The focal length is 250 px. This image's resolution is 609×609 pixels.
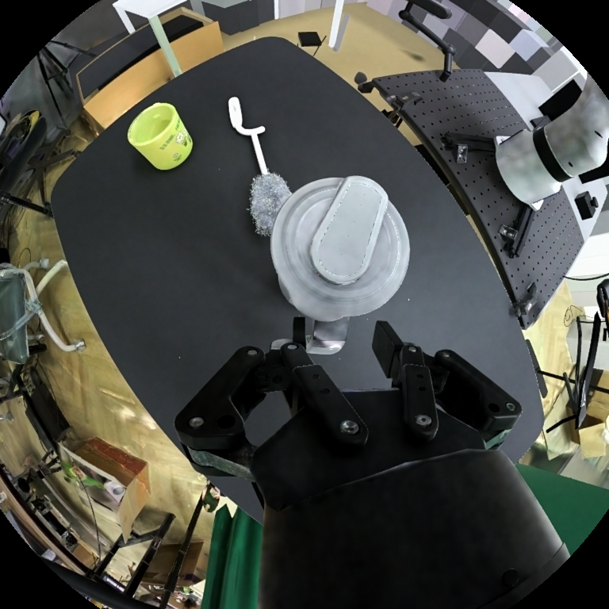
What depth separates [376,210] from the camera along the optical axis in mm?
142

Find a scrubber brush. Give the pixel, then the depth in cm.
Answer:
(271, 200), 32.5 cm

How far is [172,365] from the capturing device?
1.204 ft

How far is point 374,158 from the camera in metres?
0.383

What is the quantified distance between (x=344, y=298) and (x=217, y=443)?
0.101 m

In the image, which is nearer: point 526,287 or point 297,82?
point 297,82

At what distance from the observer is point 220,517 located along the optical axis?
1.845ft

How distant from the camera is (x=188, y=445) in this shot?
68mm

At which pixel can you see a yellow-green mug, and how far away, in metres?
(166, 138), 0.285 metres

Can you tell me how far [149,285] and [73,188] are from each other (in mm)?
339

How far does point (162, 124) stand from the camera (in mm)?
315

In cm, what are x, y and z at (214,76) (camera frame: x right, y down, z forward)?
(-19.5, -49.3, 36.3)

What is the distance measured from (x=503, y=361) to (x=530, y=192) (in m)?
0.358

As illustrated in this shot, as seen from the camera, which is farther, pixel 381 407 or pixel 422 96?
pixel 422 96

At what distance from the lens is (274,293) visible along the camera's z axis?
376mm

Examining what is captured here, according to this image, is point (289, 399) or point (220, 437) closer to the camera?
point (220, 437)

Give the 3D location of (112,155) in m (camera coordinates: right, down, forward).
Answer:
(-0.401, -0.312, 0.353)

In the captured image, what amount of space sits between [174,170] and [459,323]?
22.75 inches

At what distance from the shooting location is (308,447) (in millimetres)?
68
